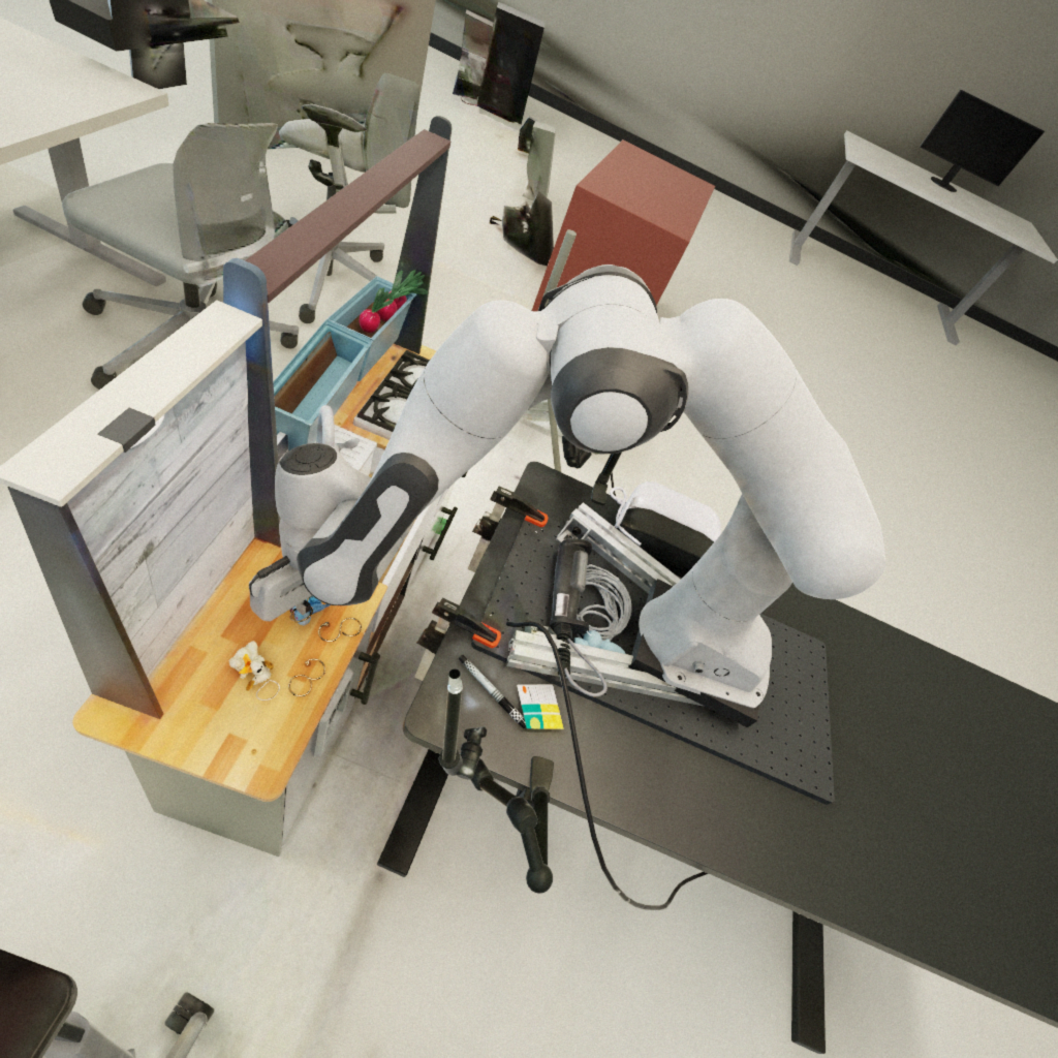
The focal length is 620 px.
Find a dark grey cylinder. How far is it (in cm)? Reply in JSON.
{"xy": [570, 569], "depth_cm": 101.6}
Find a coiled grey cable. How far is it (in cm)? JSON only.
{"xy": [620, 623], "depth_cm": 101.3}
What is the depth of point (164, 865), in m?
1.249
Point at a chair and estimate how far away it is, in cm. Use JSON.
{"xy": [161, 200], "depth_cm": 180.6}
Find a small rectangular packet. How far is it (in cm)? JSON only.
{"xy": [535, 696], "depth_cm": 90.5}
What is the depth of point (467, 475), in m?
2.187
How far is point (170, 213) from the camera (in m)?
1.783
